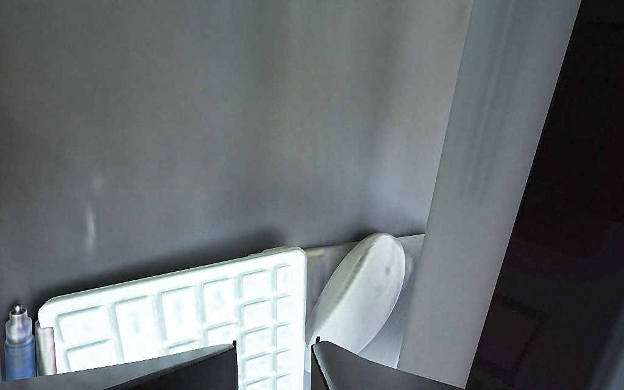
[request] Let me know the depth of the blue click pen @ [19, 364].
A) 56.2 cm
B) 9.2 cm
C) 16.8 cm
D) 30.7 cm
[reply] C
[request] In this picture, how far from the camera is the spot at [286, 77]?
A) 20.4 cm
B) 11.6 cm
C) 35.7 cm
D) 6.6 cm
[reply] A
[request] the spot at [528, 95] vs the spot at [195, 83], which is further away
A) the spot at [528, 95]
B) the spot at [195, 83]
[reply] B
